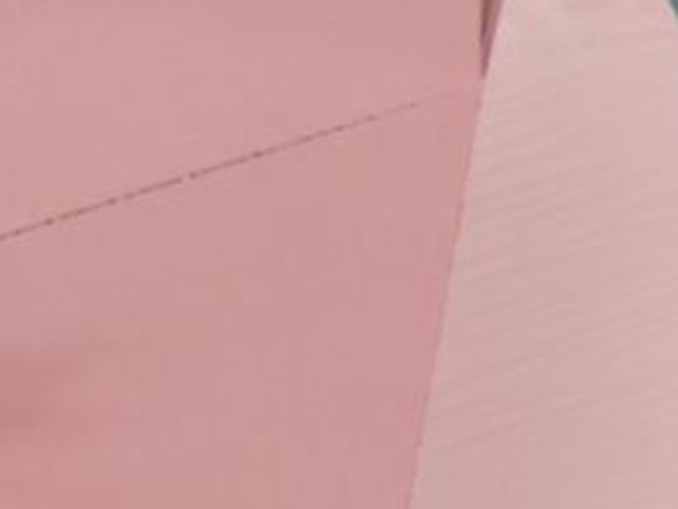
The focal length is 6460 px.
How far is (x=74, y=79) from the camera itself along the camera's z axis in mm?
2172

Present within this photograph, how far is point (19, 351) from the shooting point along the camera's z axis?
2.294 m

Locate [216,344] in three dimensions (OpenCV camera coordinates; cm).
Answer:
(-4.4, 3.3, 235.0)

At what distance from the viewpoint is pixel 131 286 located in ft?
7.511

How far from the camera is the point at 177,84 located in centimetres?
219.9

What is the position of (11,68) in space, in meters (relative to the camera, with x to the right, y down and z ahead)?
(-0.109, -0.062, 2.154)

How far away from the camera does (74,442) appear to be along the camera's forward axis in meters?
2.367

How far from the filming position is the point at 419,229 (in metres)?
2.344

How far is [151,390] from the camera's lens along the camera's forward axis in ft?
7.739

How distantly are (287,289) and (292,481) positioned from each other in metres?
0.146

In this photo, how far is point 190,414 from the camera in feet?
7.829

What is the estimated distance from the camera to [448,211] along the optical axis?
7.681 ft

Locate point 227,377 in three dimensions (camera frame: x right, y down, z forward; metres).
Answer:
(-0.041, 0.045, 2.375)
